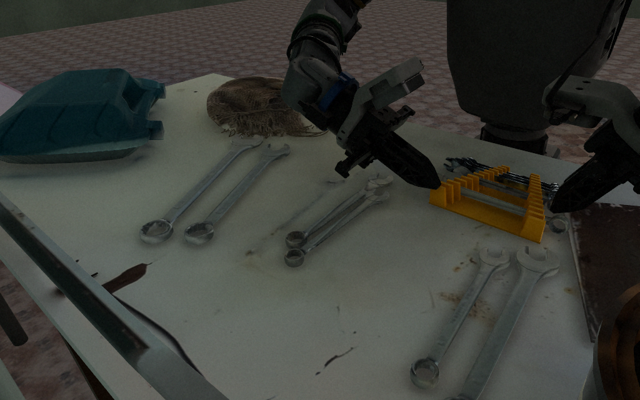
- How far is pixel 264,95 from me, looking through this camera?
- 714 millimetres
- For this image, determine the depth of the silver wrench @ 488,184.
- 476 millimetres
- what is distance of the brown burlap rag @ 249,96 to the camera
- 710 millimetres
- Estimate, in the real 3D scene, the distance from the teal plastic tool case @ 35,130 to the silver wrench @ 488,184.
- 554 millimetres
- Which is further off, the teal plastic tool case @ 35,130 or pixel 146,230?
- the teal plastic tool case @ 35,130
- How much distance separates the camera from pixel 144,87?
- 730 millimetres
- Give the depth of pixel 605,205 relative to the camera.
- 443 millimetres
